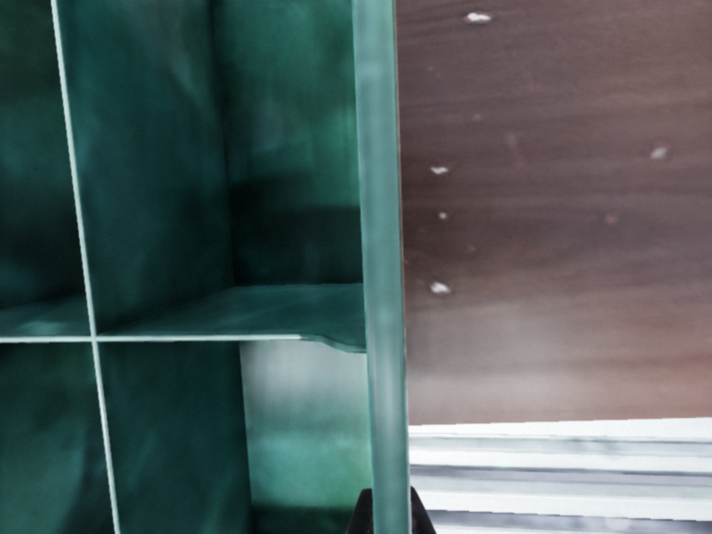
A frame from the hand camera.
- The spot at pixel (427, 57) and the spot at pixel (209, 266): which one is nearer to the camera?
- The spot at pixel (209, 266)
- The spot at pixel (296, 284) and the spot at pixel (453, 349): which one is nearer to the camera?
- The spot at pixel (296, 284)
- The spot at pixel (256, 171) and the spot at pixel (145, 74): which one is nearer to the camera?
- The spot at pixel (145, 74)
